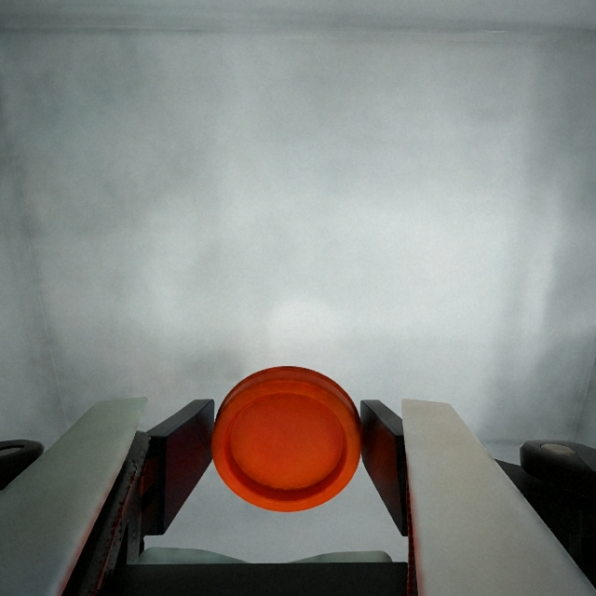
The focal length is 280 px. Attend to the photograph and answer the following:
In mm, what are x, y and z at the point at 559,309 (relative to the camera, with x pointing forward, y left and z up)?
(179, -167, -7)

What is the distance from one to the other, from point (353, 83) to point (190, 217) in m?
0.114

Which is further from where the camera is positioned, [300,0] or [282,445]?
[300,0]

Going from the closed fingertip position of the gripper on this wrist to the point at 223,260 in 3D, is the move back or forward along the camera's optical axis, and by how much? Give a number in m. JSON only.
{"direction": "forward", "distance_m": 0.059}

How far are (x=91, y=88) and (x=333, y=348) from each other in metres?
0.194

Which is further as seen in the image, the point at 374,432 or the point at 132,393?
the point at 132,393

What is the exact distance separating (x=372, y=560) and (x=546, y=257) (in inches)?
8.15

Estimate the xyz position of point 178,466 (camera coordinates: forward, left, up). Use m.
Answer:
(0.072, 0.031, -0.043)

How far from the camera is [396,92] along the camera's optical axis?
0.150 m

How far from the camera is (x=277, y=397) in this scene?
0.306 ft

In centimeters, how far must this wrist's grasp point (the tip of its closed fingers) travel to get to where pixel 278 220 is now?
10.8

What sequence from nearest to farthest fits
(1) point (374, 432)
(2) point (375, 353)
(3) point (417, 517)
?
1. (3) point (417, 517)
2. (1) point (374, 432)
3. (2) point (375, 353)

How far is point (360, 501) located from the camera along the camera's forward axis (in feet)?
0.531

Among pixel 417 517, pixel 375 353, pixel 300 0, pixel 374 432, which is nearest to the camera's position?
pixel 417 517

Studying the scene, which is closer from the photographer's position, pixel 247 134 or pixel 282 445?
pixel 282 445

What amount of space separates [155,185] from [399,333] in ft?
0.554

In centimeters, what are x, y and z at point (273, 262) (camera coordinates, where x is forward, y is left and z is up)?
(16.6, 1.5, 2.1)

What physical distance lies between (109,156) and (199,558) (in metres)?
0.184

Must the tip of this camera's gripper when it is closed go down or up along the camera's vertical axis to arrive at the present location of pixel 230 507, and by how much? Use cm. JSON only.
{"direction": "down", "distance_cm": 6.9}

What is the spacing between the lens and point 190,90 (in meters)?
0.146

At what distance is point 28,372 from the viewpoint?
163 mm

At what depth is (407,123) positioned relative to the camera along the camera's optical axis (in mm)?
153

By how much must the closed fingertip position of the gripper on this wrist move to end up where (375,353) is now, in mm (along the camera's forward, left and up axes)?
(75, -54, 12)

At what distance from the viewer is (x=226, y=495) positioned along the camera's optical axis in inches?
6.40

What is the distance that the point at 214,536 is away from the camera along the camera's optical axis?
14.3 cm

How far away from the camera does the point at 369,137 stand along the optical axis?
0.154 metres

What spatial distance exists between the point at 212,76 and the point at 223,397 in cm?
18.4
